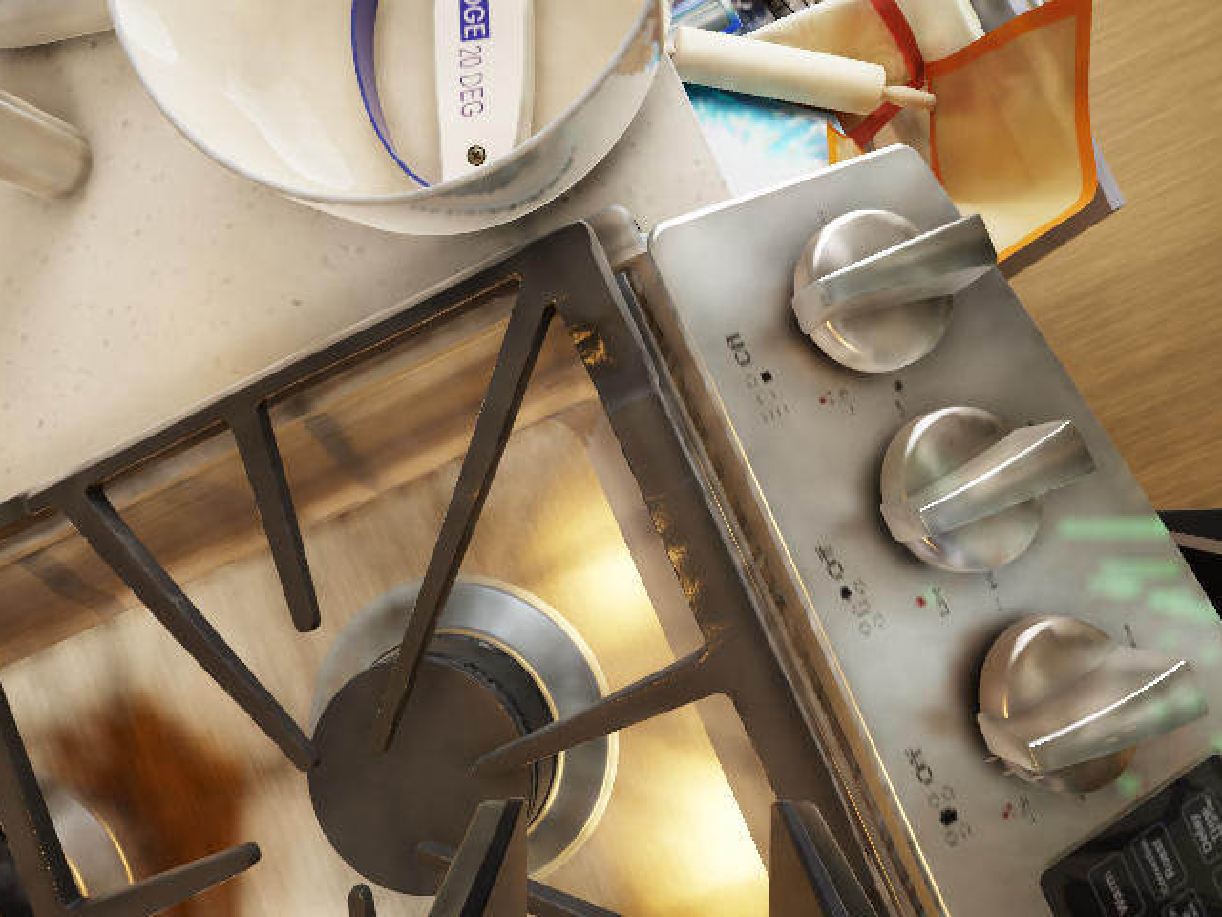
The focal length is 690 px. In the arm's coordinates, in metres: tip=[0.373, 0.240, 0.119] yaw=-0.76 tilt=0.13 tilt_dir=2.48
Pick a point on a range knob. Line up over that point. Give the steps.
Range knob: pixel (974, 501)
Going straight down, the gripper lands at: (696, 606)
Error right in the image ≈ 0.080 m
Error up in the image ≈ 0.048 m
Image right, in the arm's axes = (cos(yaw), sin(yaw)) = (cos(-0.76), sin(-0.76)) = (0.725, -0.689)
Image up, in the arm's axes = (-sin(yaw), cos(yaw)) = (0.689, 0.725)
Move = error right · image right + error up · image up = 0.080 · (0.725, -0.689) + 0.048 · (0.689, 0.725) = (0.091, -0.020) m
New position = tip + move = (0.373, 0.240) + (0.091, -0.020) = (0.464, 0.220) m
Distance to move = √(0.091² + (-0.020)²) = 0.093 m
Already lined up (within 0.02 m)? 0.093 ≥ 0.02, so no
